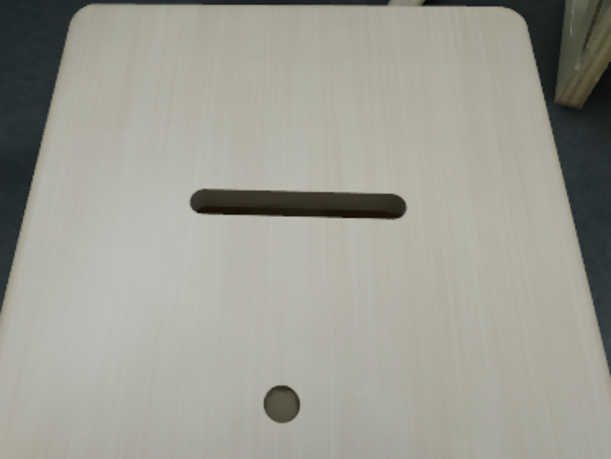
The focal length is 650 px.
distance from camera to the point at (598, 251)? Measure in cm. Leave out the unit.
29.7
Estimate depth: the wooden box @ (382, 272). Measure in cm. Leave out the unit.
16.9
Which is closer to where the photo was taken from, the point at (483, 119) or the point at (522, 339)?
point at (522, 339)
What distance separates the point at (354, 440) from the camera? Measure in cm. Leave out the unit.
15.1
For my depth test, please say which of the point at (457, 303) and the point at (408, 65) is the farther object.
point at (408, 65)
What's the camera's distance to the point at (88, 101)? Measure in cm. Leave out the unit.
18.8
